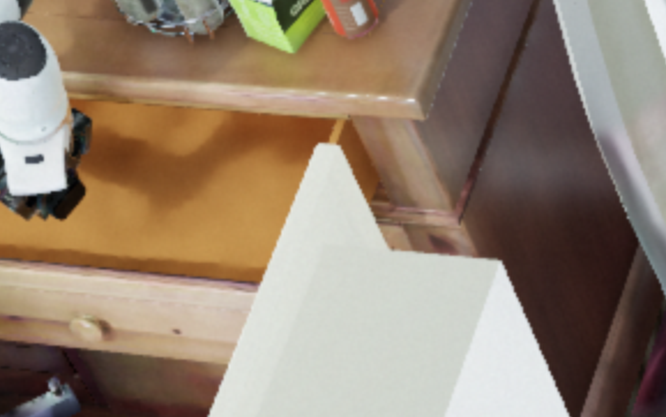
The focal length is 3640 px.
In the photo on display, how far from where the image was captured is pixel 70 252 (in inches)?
170.64

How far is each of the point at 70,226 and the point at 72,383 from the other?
560mm

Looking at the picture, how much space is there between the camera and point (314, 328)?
2348 millimetres

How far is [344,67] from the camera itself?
13.268 ft

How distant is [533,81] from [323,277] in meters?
2.07

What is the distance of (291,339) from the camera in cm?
234.8

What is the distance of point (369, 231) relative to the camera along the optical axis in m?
2.45

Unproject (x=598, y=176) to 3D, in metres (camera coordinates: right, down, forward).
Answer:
(0.336, -0.041, 4.638)

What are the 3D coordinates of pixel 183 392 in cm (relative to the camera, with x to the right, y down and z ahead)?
(-19.3, 23.8, 470.5)

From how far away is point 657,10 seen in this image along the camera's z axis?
292.1cm

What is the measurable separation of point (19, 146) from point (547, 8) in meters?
0.79

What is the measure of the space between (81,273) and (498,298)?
1.80m

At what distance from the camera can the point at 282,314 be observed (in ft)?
7.69

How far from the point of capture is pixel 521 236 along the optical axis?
442.0 centimetres
